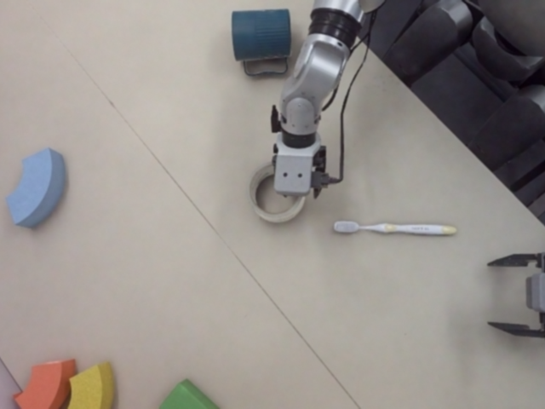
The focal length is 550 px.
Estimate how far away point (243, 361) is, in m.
0.863
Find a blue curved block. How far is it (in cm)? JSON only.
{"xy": [23, 204], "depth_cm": 89.9}
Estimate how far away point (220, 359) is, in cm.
86.8
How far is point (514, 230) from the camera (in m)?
0.846
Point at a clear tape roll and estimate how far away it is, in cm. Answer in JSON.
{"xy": [265, 172], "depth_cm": 88.0}
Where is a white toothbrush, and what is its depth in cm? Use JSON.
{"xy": [405, 228], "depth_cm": 85.6}
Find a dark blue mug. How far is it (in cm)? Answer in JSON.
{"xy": [261, 41], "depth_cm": 87.7}
